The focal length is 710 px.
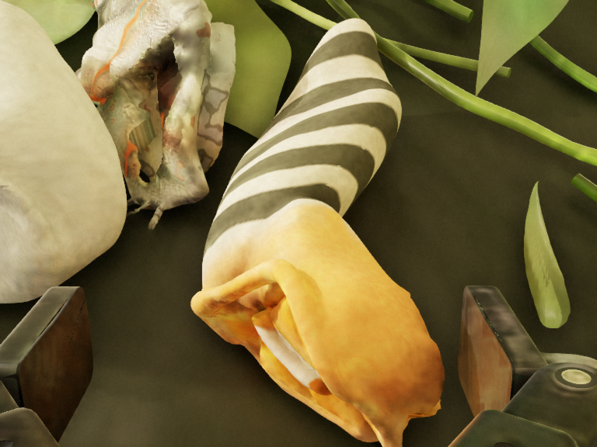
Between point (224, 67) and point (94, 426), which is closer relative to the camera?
point (94, 426)

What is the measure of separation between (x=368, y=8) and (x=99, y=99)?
105 millimetres

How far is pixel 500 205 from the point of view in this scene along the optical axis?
0.209 meters

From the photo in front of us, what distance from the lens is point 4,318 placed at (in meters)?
0.191

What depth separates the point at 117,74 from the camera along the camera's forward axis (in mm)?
206

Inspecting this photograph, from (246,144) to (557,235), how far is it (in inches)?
3.84

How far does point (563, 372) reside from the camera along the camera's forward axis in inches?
4.18

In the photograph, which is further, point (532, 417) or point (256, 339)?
point (256, 339)

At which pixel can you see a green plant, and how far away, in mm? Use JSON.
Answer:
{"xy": [525, 22], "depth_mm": 167}

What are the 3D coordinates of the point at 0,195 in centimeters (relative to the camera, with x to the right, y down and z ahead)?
(-6.8, -0.6, 16.1)

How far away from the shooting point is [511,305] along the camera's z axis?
0.190 metres

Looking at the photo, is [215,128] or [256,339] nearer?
[256,339]

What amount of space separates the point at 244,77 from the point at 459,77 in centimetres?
7.2

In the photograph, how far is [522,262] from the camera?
197 millimetres

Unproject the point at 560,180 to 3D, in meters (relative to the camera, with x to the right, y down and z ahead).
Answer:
(0.079, -0.013, 0.213)

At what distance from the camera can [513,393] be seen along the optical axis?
11.4 cm

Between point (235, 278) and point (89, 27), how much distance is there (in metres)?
0.153

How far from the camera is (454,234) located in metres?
0.203
